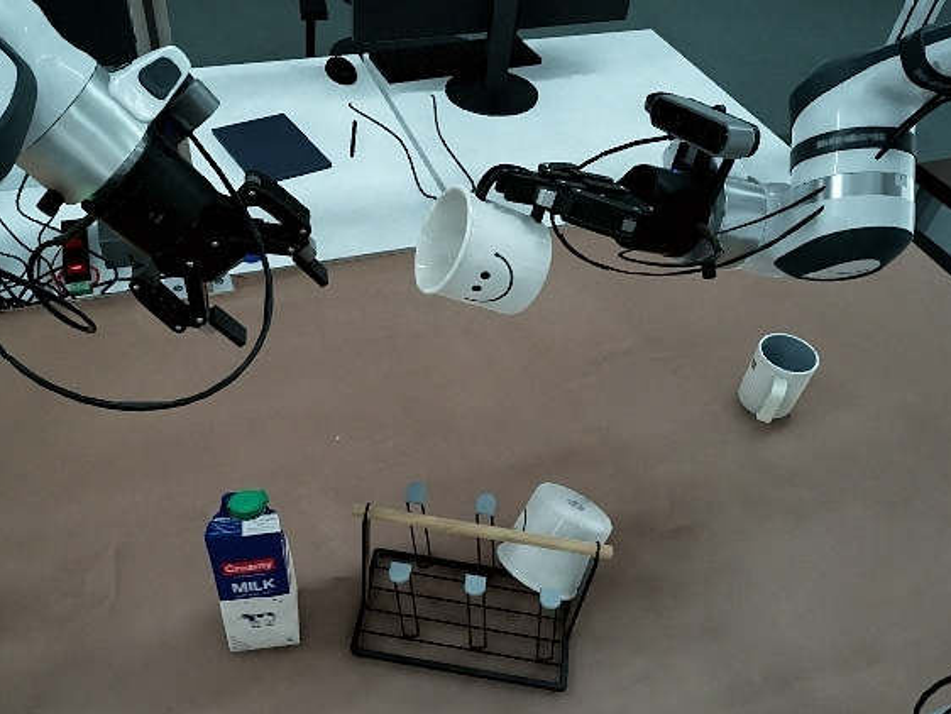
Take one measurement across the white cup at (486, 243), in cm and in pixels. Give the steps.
True span ≈ 11.8 cm
Edges: (471, 304), (506, 164)
Span in the image = √((506 − 471)² + (304 − 164)²) = 144 px
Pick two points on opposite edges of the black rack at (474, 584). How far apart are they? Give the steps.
True span ≈ 19.5 cm
Edges: (457, 673), (488, 494)
Span in the image = √((488 − 457)² + (673 − 494)²) = 182 px
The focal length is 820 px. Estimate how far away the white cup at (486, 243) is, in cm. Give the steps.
Depth = focal length × true span / span in the image = 820 × 11.8 / 144 = 67.2 cm
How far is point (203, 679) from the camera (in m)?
0.85
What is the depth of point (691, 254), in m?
0.75
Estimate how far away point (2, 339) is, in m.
1.16
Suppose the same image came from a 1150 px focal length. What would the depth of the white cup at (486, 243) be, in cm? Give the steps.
Depth = focal length × true span / span in the image = 1150 × 11.8 / 144 = 94.2 cm
